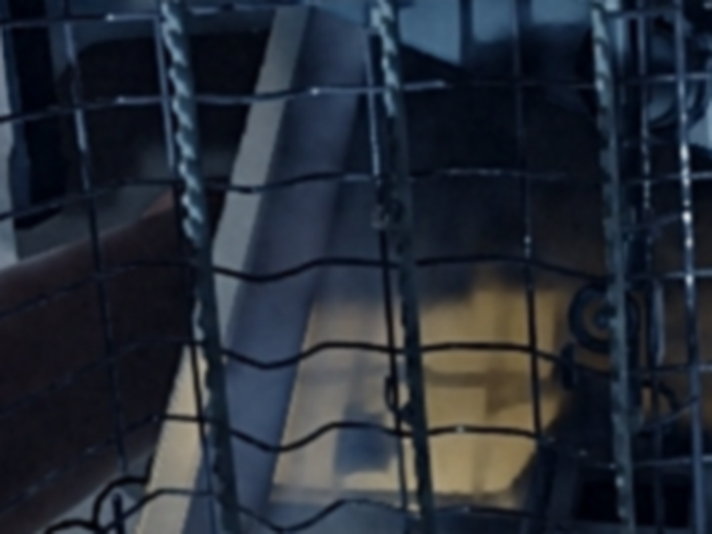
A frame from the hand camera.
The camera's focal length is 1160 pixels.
Range to the spot at pixel (136, 57)? Tell me briefly.
Estimated at 111.4 cm.
Please identify which of the spot at pixel (6, 290) and the spot at pixel (482, 362) is nearest the camera. Tell me briefly.
The spot at pixel (482, 362) is closer to the camera.
Say whether the spot at pixel (548, 224) sits closer to the lens than the spot at pixel (543, 174) does. Yes or no?
no
Guess how far the spot at pixel (434, 322) is from the lens. Tell me briefly.
About 65.6 cm.
Judging from the image, how far is the spot at pixel (136, 57) from the spot at pixel (665, 405)? Tell me briefly.
69.5 cm or so.
The spot at pixel (665, 405) is how far from the camera? Tell me briefly.
About 58.9 cm.
